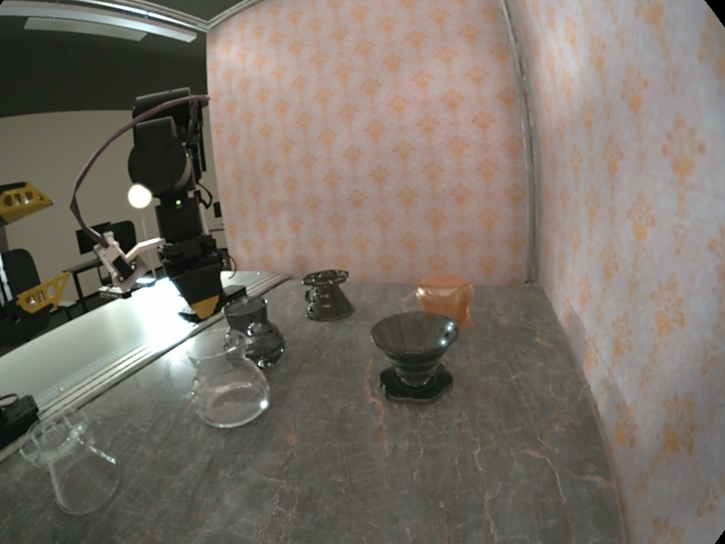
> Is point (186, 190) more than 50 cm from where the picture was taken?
No.
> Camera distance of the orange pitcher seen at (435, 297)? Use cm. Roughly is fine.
The depth is 48 cm.
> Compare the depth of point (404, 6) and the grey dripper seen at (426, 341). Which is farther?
Point (404, 6) is further away.
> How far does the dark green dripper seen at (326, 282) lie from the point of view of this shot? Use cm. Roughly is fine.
About 61 cm from the camera.
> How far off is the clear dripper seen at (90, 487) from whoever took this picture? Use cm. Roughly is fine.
I'd estimate 17 cm.
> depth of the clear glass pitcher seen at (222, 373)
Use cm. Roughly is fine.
Around 31 cm.
